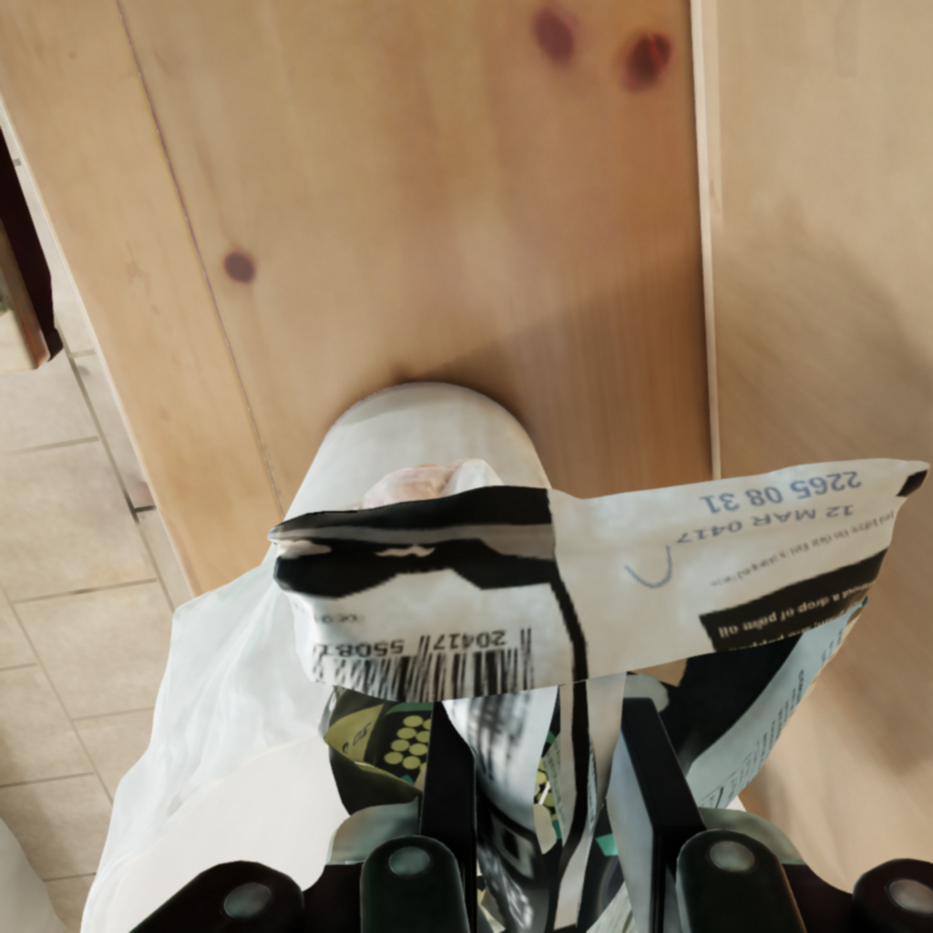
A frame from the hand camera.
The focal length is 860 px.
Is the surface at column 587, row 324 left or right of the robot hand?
right
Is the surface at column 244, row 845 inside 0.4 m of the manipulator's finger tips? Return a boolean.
true
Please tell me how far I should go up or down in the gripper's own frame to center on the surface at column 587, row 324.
up by 0.034 m
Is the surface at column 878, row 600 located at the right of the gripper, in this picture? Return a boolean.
true
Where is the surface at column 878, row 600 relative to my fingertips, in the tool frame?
right by 0.171 m; down by 0.071 m; forward by 0.225 m
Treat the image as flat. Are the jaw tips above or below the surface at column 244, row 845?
above
